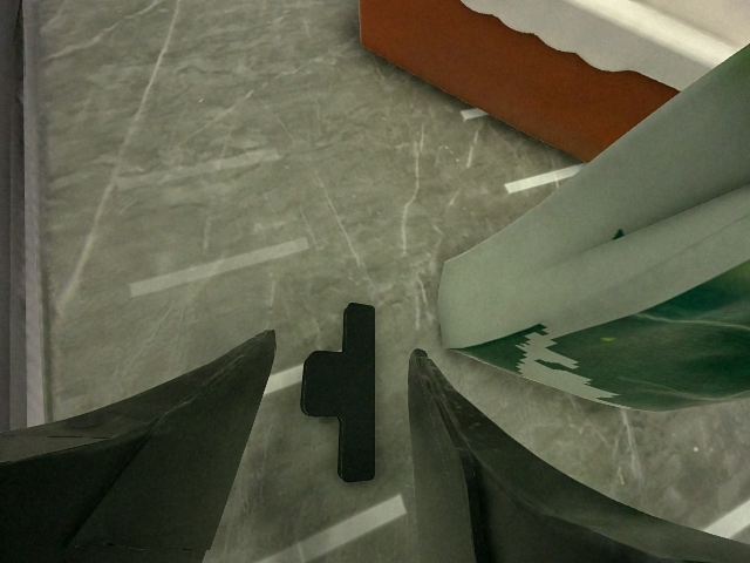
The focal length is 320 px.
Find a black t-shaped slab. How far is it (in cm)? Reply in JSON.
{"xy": [346, 394], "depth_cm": 18.7}
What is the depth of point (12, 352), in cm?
21.8
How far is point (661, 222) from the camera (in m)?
0.104
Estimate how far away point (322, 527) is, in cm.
17.3
